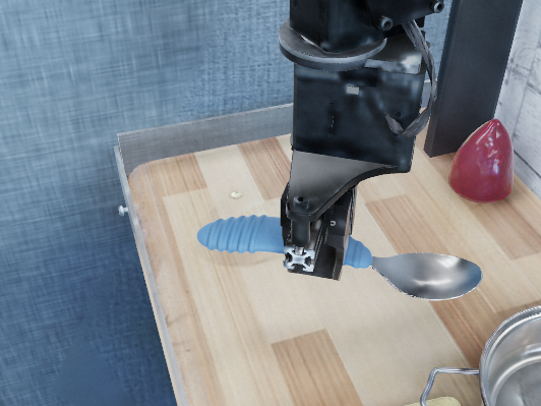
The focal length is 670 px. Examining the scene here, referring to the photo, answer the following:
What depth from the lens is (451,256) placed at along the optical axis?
1.013 feet

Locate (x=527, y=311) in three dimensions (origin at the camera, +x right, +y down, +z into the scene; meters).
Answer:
(0.122, 0.052, 0.319)

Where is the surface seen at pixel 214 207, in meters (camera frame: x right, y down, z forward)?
(-0.035, 0.002, 0.425)

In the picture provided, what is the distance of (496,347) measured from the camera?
309 millimetres

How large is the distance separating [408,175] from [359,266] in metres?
0.16

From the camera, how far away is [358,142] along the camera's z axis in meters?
0.25

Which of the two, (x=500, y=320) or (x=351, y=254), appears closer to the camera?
(x=351, y=254)

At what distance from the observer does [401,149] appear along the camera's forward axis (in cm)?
24.5

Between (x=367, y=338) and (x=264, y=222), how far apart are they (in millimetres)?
89

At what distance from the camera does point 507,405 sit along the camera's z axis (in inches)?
12.38

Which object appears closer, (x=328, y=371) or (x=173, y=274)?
(x=328, y=371)

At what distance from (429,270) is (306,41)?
0.13m

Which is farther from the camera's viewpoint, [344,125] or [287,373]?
[287,373]

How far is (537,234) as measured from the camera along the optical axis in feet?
1.32

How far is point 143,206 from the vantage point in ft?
1.40

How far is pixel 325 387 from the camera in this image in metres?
0.33

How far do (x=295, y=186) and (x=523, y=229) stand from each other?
0.723 ft
